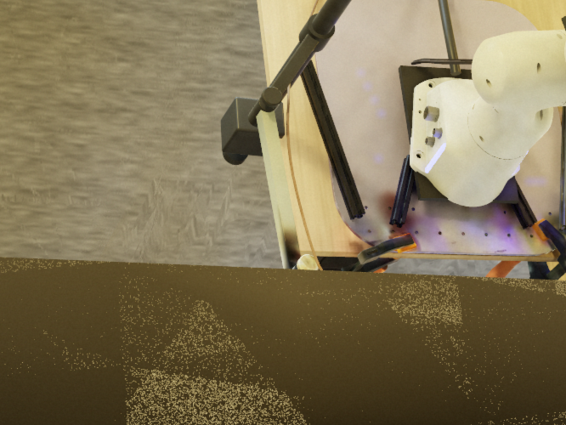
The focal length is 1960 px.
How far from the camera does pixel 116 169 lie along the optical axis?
3822mm

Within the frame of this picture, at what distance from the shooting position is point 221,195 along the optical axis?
12.707 feet

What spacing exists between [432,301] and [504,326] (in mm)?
43

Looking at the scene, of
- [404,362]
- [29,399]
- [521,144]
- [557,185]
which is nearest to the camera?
[29,399]

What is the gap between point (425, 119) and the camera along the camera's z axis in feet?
10.087

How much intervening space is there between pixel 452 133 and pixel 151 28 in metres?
1.124

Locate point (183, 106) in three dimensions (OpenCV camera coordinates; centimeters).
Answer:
(-19.8, -21.2, 393.0)

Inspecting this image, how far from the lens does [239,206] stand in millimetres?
3876

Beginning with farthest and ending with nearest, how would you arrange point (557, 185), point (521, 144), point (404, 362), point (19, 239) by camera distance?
point (19, 239) > point (557, 185) > point (521, 144) > point (404, 362)

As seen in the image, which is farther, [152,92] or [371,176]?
[152,92]

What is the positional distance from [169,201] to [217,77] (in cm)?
30.7

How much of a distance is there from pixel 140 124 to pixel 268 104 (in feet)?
3.988

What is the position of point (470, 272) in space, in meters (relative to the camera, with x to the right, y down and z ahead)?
(0.380, 0.122, 3.986)

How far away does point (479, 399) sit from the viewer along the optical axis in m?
1.053

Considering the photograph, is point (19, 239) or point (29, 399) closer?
point (29, 399)

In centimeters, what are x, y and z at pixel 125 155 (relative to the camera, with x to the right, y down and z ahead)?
(-30.8, -11.0, 384.1)

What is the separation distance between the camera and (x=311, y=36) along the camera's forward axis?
2817 mm

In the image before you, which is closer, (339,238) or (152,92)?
(339,238)

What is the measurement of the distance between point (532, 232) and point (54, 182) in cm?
104.7

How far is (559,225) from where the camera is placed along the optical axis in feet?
10.373

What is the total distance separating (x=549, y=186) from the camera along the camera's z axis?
3191 mm

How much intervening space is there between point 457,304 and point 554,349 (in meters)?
0.060

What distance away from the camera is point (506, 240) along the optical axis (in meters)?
3.122
